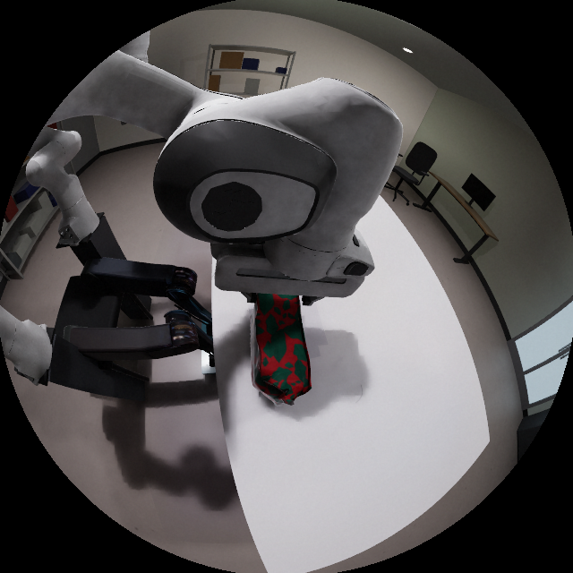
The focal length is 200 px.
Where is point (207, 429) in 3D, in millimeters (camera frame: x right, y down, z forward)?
(-407, 734, 791)

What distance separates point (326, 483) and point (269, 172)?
0.445 metres

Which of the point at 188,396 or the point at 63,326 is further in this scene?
the point at 188,396

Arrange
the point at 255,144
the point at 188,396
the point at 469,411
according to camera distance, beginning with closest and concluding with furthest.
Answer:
the point at 255,144 → the point at 469,411 → the point at 188,396

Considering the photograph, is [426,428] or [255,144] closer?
[255,144]

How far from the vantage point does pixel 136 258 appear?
4.034 ft

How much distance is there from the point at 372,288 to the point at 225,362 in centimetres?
40.5

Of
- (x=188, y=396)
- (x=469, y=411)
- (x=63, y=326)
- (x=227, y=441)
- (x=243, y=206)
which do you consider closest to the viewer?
(x=243, y=206)

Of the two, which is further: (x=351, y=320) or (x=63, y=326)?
(x=63, y=326)

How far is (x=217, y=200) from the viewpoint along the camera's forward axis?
91 millimetres

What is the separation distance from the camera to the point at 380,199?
854mm

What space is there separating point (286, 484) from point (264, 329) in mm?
287

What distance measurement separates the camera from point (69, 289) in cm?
55.3

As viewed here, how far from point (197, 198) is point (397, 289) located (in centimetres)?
57.9

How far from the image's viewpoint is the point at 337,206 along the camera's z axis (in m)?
0.131

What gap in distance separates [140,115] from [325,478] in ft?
1.837

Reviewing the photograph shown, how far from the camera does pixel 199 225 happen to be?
102mm

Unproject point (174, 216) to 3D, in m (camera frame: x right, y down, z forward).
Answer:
(-0.065, -0.041, 0.098)

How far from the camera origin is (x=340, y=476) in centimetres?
24.3

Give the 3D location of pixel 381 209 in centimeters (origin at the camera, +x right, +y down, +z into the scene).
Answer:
(43.1, -35.0, 79.0)

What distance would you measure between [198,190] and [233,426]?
1.127 feet

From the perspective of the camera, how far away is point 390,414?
32.6 centimetres

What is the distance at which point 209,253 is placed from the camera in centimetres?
139.2
